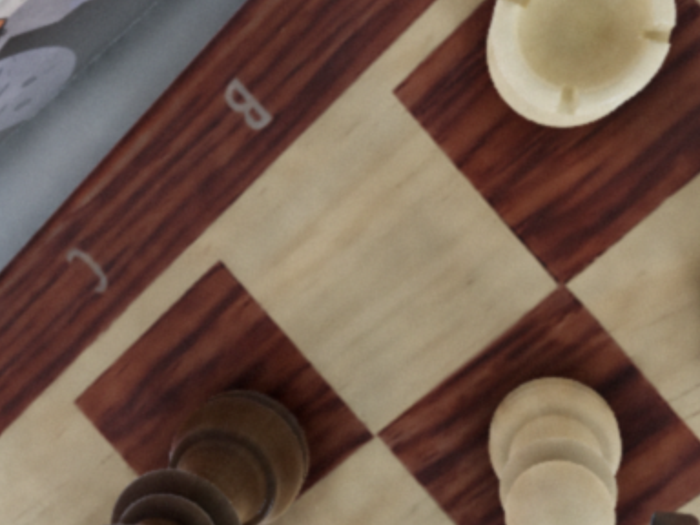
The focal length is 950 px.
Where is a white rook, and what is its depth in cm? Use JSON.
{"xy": [580, 61], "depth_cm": 7.8}
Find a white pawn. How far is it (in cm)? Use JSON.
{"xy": [538, 422], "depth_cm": 11.0}
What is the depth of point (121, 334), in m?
0.129
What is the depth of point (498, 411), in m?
0.117
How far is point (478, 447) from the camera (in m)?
0.121
